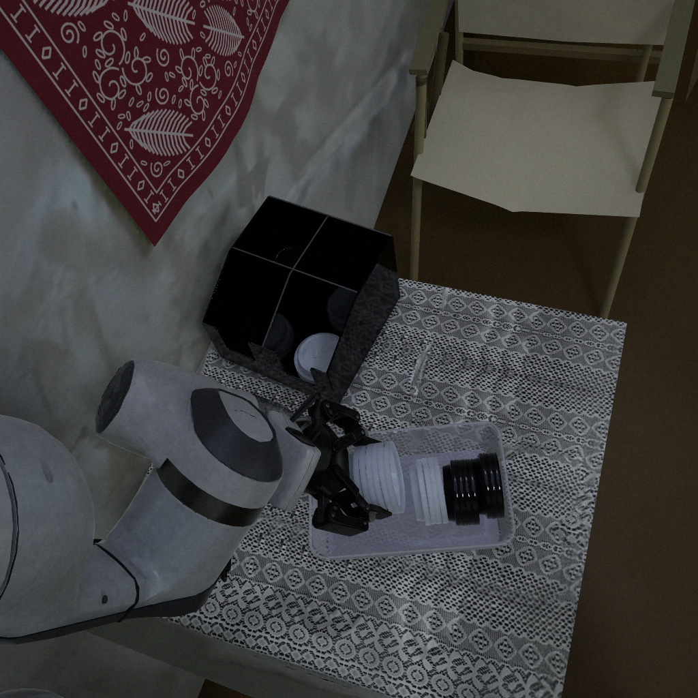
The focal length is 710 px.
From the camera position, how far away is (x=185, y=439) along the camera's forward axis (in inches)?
21.94

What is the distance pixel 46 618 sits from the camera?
0.419m

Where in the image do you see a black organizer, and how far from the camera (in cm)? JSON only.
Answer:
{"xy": [263, 326], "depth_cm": 110.6}

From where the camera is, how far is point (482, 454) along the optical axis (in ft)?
2.899

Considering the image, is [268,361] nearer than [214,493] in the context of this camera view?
No

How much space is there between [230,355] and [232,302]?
78 mm

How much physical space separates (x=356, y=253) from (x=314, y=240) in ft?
0.274

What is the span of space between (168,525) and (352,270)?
624 mm

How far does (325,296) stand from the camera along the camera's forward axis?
99.1cm

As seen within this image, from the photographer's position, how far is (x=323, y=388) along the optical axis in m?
0.986

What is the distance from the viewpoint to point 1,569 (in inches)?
12.97

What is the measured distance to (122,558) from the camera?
551mm

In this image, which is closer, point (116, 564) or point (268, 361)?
point (116, 564)

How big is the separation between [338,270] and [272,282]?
0.124 metres

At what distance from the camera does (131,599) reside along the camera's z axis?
0.527 m

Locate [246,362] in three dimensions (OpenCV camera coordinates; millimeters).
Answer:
(-151, 20, 1052)

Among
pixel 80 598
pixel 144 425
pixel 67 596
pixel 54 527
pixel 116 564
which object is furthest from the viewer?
pixel 144 425

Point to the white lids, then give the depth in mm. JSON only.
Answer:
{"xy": [426, 490], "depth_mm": 858}

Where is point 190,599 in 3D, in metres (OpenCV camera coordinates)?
(-0.128, 0.203, 0.577)
